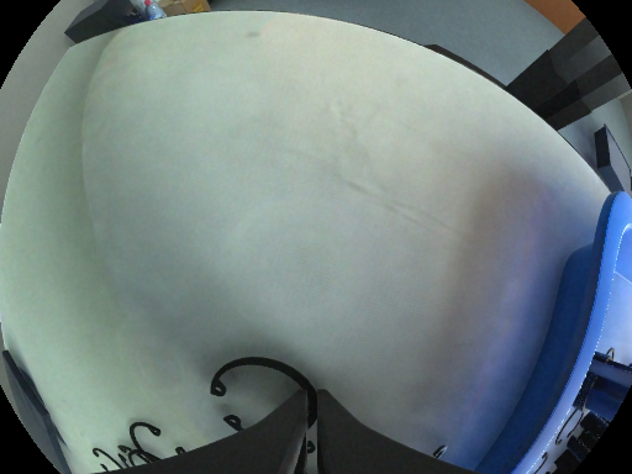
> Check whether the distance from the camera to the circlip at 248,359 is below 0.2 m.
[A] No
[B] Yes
[B] Yes
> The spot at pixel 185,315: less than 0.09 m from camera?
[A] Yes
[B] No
[A] Yes
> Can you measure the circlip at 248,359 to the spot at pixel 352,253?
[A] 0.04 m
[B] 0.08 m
[A] 0.04 m
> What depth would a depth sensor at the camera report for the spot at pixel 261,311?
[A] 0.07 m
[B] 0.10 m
[A] 0.07 m
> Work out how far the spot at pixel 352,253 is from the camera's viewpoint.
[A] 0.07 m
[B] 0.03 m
[A] 0.07 m
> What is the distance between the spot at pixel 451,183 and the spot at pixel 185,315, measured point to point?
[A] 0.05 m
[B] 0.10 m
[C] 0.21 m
[B] 0.10 m
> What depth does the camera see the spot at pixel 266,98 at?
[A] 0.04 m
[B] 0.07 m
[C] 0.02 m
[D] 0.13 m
[B] 0.07 m
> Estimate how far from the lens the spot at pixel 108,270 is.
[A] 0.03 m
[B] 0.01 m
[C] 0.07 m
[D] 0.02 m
[C] 0.07 m
